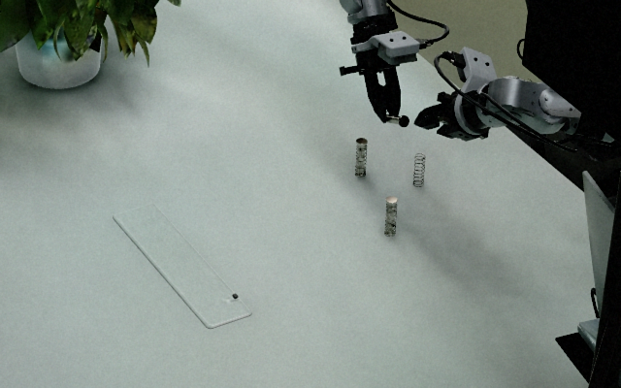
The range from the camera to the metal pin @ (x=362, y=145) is 3.1 metres.
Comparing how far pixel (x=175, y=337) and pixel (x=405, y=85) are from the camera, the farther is pixel (x=405, y=85).
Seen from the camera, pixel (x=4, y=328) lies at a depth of 2.8 metres.
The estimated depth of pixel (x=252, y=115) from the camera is 3.2 metres.
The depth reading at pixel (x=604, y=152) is 3.2 metres.
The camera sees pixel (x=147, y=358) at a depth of 2.7 metres.
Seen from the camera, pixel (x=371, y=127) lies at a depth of 3.2 metres.
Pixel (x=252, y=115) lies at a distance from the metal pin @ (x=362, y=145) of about 0.2 metres.
